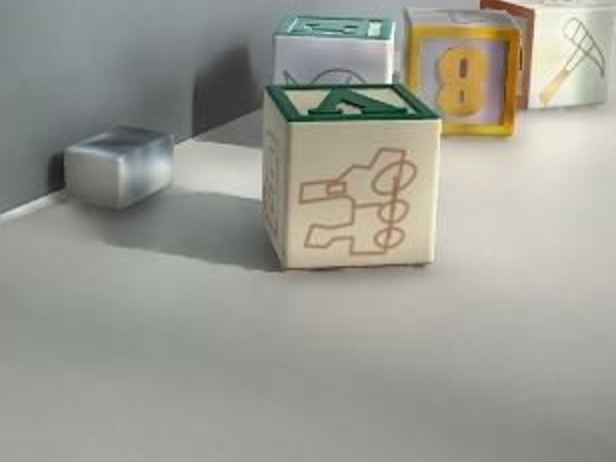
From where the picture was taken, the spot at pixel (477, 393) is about 19.7 centimeters away.
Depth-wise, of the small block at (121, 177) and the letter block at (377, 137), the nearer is the letter block.
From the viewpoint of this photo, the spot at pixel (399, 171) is 23.9 centimeters away.
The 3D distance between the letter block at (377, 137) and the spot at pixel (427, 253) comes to 2.6 centimeters.
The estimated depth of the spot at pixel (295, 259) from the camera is 24.1 centimeters.
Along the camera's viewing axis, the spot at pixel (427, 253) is 24.6 centimeters out.
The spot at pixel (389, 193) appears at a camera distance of 24.0 centimeters.
